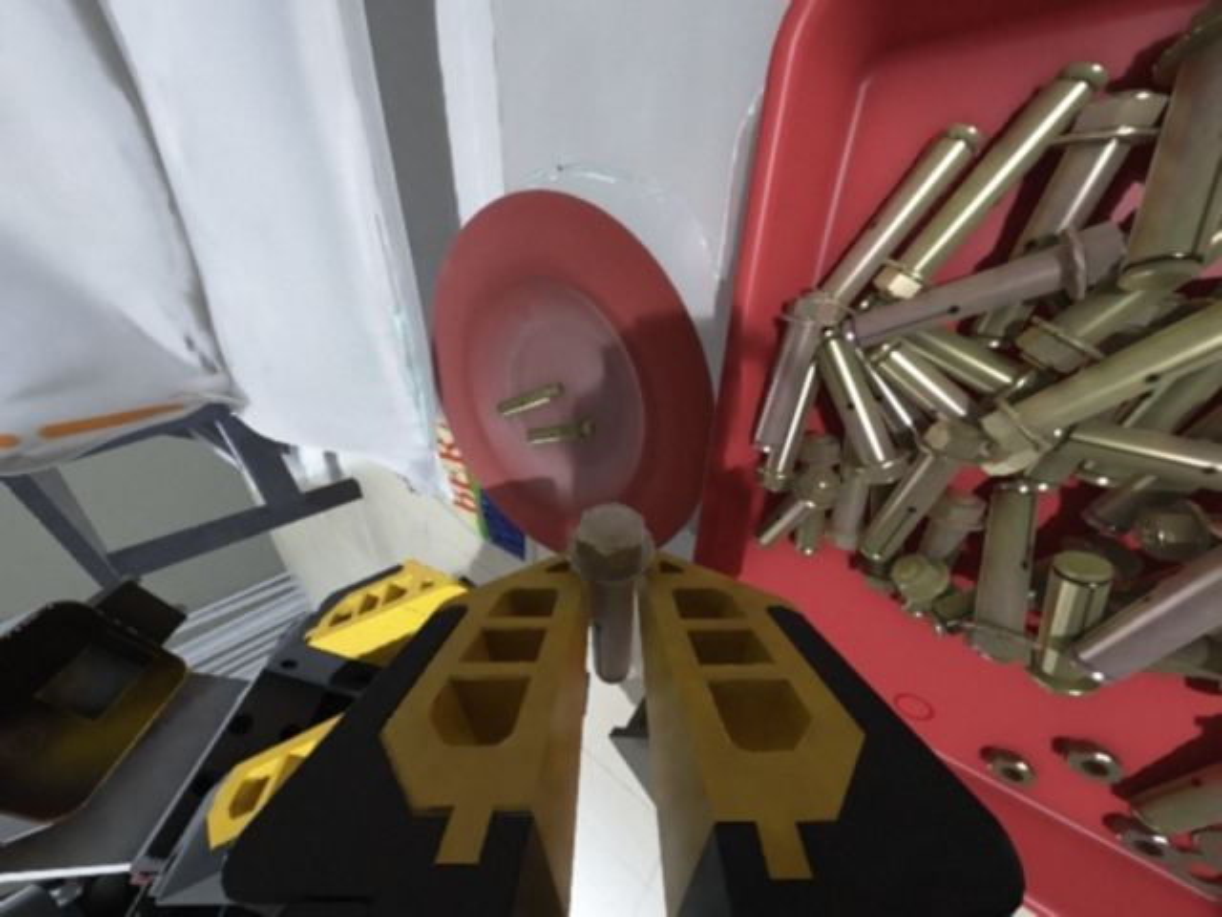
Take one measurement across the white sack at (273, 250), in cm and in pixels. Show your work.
Actual size: about 12.0 cm
Opposite edges: (196, 265), (404, 225)
Apparent size = sqrt((404 - 196)^2 + (265 - 225)^2) = 212 px
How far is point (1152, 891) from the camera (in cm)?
14.7
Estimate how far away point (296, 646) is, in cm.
13.7
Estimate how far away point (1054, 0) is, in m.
0.09
